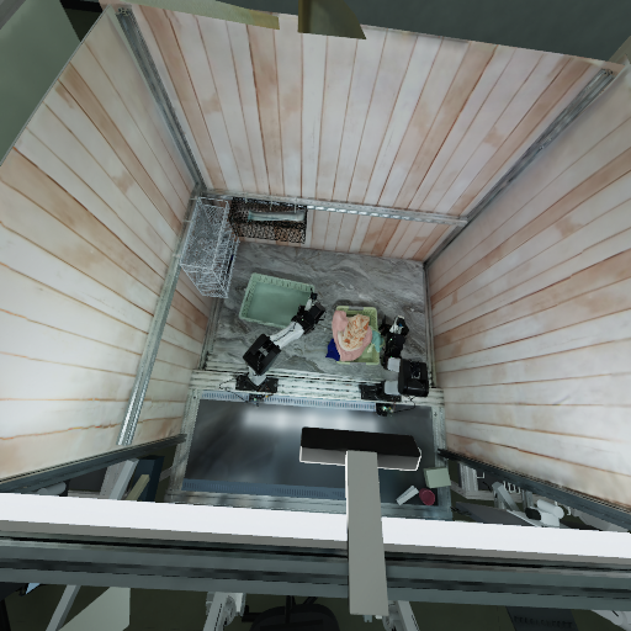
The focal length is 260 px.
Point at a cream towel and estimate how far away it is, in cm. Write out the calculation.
Location: (355, 332)
Edge pixels: (345, 351), (358, 314)
Span in pixels = √((358 - 345)² + (351 - 314)²) = 39 px
Real span ≈ 19.3 cm
Distance from the camera = focal length × real span / span in pixels = 260 × 19.3 / 39 = 128.7 cm
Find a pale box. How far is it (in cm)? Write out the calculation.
Location: (440, 476)
Edge pixels: (425, 479), (448, 475)
Span in pixels = √((448 - 425)² + (479 - 475)²) = 23 px
Real span ≈ 10.7 cm
Distance from the camera = focal length × real span / span in pixels = 260 × 10.7 / 23 = 121.0 cm
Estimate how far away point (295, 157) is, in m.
0.980
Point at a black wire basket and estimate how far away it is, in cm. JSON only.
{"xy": [271, 222], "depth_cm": 109.5}
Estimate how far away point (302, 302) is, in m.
1.394
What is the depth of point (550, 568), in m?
0.306
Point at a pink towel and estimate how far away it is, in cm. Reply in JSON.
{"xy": [339, 317], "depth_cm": 125.8}
